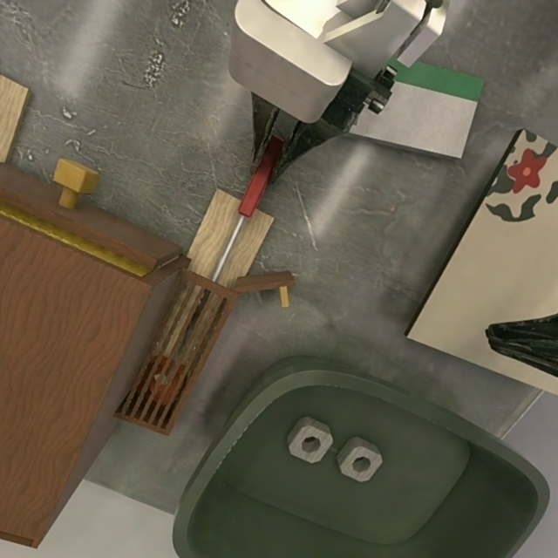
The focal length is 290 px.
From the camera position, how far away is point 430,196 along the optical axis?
29.3 centimetres

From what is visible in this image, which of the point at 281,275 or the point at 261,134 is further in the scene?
the point at 281,275

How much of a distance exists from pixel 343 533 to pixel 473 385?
25.1 centimetres

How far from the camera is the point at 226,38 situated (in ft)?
0.820

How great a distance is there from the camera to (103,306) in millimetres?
178

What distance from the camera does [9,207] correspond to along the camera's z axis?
20.5 cm

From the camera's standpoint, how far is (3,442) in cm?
19.3

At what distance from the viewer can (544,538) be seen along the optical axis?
13.61 inches

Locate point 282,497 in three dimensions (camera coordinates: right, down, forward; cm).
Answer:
(0.4, 27.0, 35.9)

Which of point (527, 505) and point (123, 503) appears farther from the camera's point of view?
point (123, 503)

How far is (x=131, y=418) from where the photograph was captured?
0.269 meters

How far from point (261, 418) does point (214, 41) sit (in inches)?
14.76

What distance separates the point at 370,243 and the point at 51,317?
0.270 m

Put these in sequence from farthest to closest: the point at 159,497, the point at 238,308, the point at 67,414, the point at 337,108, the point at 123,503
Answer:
1. the point at 123,503
2. the point at 159,497
3. the point at 238,308
4. the point at 67,414
5. the point at 337,108

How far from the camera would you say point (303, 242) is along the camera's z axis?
0.964ft

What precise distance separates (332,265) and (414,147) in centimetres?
13.3

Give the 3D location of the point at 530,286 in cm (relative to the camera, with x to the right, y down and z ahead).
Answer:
(24.2, 0.7, 27.9)
